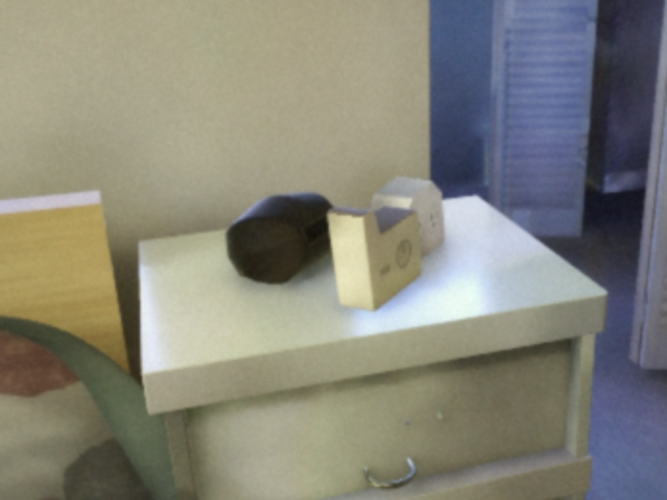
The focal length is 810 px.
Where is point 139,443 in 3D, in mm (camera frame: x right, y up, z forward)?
(-201, -200, 850)

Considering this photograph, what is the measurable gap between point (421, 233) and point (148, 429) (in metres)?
0.362

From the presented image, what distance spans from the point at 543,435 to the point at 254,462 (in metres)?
0.314

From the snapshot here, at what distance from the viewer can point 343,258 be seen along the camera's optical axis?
789mm

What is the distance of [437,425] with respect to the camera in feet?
2.757

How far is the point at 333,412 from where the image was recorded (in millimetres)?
806

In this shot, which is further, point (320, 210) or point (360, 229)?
point (320, 210)

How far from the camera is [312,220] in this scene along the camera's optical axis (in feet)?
2.920

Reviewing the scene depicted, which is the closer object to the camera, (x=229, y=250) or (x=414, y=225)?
(x=414, y=225)

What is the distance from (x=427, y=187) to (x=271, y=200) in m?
0.174

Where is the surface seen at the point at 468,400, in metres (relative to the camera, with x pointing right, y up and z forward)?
(0.140, -0.157, 0.838)

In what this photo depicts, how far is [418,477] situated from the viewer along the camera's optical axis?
85.8 cm

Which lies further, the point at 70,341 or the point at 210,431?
the point at 70,341

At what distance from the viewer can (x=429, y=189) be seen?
35.90 inches

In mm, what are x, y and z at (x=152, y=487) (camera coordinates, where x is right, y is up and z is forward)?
(-184, -242, 835)

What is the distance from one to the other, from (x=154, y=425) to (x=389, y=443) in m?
0.246

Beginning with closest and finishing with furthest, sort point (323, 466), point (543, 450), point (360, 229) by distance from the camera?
point (360, 229) < point (323, 466) < point (543, 450)

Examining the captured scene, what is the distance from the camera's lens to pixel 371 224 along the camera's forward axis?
0.771 m

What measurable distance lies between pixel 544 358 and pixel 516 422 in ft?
0.255

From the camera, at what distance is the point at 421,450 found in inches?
33.34

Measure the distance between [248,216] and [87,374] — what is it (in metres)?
0.234

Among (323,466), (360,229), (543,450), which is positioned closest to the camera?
(360,229)

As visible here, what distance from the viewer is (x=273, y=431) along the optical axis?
798mm
